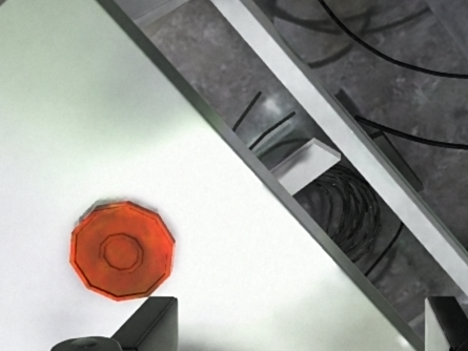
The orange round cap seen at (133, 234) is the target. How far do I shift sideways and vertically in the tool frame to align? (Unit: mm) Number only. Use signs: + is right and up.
-113, -21
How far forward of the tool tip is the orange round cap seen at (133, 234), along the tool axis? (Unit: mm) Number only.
258
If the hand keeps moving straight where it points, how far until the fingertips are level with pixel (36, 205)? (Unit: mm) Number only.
262
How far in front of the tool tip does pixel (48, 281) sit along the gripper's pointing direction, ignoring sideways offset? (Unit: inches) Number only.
10.8
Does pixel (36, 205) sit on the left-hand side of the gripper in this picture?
Yes.
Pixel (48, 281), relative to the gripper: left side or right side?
left
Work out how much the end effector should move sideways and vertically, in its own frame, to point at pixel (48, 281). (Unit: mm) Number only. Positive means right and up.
-170, -52
